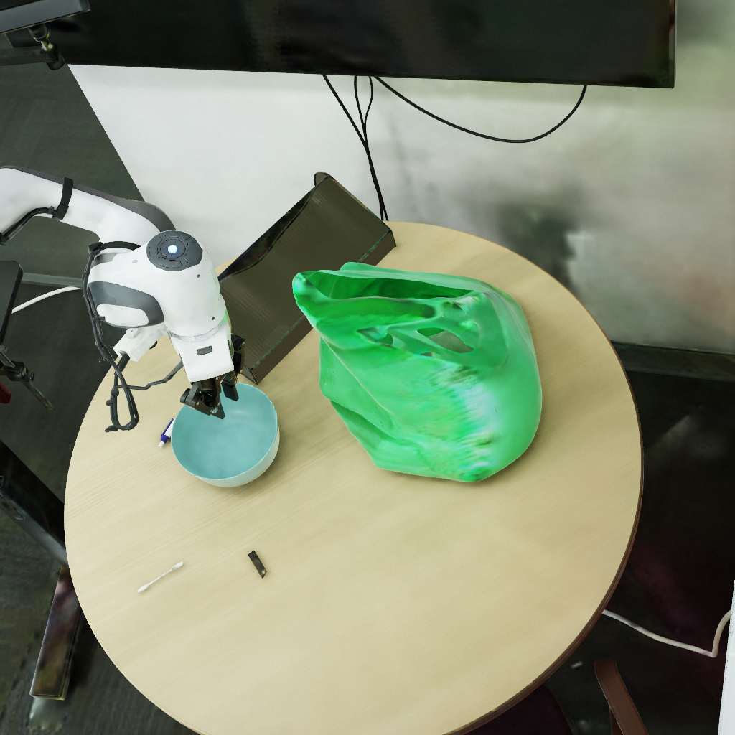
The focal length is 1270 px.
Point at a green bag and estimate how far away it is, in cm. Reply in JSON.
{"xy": [443, 340], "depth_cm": 188.7}
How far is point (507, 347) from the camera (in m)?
1.781
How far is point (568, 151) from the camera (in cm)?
220.0
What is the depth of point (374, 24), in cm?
189.4
